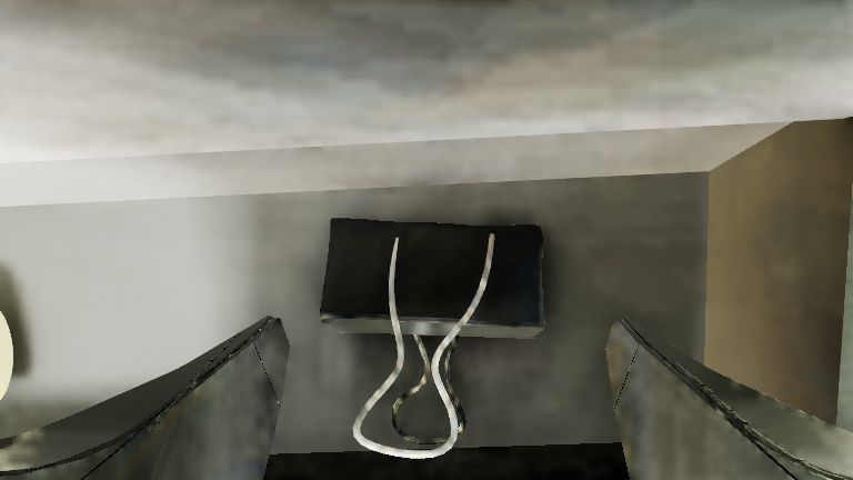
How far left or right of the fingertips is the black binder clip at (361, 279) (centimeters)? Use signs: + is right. -1.9
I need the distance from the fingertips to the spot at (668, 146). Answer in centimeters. 5.6
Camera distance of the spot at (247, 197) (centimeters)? 17.5
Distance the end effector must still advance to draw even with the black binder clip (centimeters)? 1.5
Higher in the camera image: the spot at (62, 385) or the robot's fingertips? the robot's fingertips
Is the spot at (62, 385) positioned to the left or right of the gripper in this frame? left
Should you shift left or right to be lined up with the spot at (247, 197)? left
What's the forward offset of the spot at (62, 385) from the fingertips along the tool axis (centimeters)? 0.7
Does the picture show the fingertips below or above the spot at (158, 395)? above
